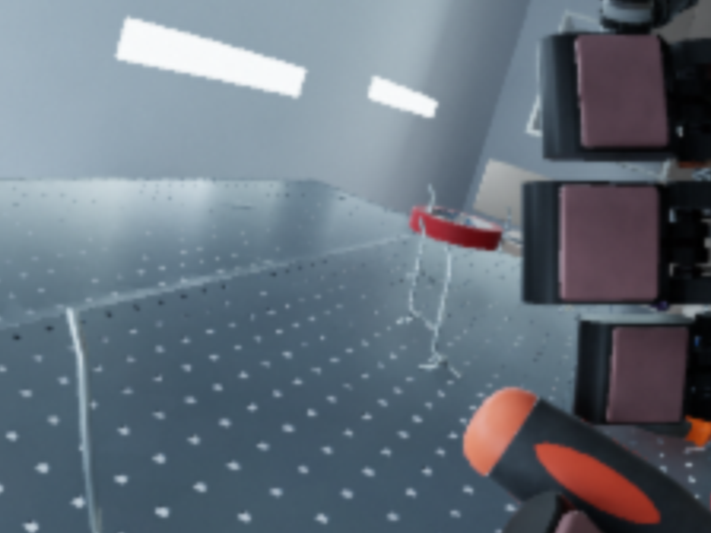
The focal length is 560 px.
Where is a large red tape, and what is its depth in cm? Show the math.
Pixel: (449, 226)
Edges: (412, 215), (500, 241)
Span in pixels = √((500 - 412)² + (241 - 215)²) = 92 px
Actual span ≈ 10.3 cm
Depth = focal length · actual span / span in pixels = 560 · 10.3 / 92 = 62.7 cm
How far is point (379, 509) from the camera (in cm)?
24.4
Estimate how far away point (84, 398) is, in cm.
14.0
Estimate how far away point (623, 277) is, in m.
0.11
